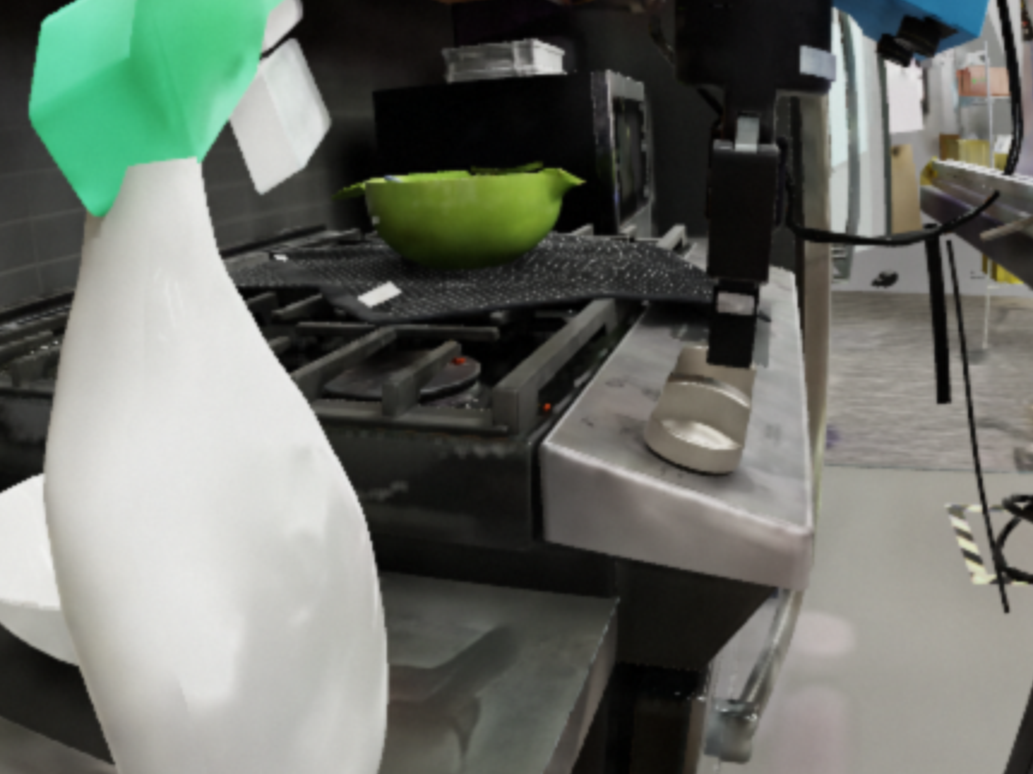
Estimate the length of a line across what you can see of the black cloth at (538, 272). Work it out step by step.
Actual span ≈ 37.9 cm
Opposite edges: (276, 290), (691, 262)
Apparent span = sqrt((691 - 276)^2 + (290 - 262)^2) = 416 px
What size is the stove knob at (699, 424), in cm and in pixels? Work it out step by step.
Actual span ≈ 4.7 cm
Opposite edges: (653, 409), (744, 440)
Apparent span = sqrt((744 - 653)^2 + (440 - 409)^2) = 96 px
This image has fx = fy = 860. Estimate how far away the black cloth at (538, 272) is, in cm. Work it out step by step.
Distance from the camera = focal length * actual span / apparent span = 860 * 37.9 / 416 = 78.4 cm
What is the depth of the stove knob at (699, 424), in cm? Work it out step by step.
Distance from the camera = focal length * actual span / apparent span = 860 * 4.7 / 96 = 42.1 cm
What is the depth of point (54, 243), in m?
0.835
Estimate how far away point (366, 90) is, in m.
1.449
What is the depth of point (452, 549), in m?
0.432
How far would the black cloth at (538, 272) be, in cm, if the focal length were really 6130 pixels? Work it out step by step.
Distance from the camera = focal length * actual span / apparent span = 6130 * 37.9 / 416 = 558.5 cm
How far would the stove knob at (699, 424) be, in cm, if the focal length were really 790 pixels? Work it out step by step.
Distance from the camera = focal length * actual span / apparent span = 790 * 4.7 / 96 = 38.7 cm
